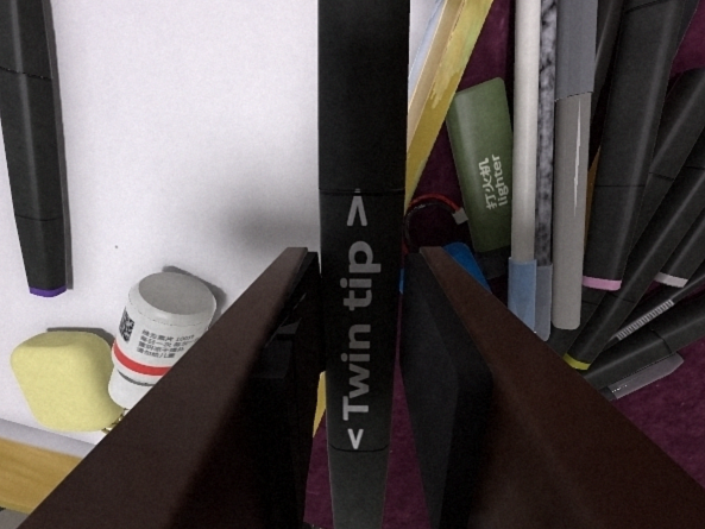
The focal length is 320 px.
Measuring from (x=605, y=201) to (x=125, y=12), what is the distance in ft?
0.66

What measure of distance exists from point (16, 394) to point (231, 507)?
0.27 meters

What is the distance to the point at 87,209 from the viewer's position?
15.1cm

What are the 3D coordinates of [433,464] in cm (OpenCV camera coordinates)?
(1.0, 2.4, 3.8)

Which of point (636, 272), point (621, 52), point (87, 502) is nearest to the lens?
point (87, 502)

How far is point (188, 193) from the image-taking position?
146 millimetres

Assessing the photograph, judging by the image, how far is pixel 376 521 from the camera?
0.275 ft

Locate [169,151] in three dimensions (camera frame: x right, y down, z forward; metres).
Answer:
(-0.082, -0.050, 0.140)

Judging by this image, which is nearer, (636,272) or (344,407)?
(344,407)

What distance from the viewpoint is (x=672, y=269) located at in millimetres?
145

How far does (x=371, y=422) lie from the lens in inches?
2.78

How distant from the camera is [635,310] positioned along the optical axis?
16.1cm

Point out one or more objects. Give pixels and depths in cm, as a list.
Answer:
- white pen (523, 100): 12.1 cm

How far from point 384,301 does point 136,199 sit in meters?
0.14

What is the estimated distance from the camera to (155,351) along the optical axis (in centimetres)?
13.5

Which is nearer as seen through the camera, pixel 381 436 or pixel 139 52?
pixel 381 436

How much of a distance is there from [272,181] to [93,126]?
82mm

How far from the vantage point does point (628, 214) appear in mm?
122
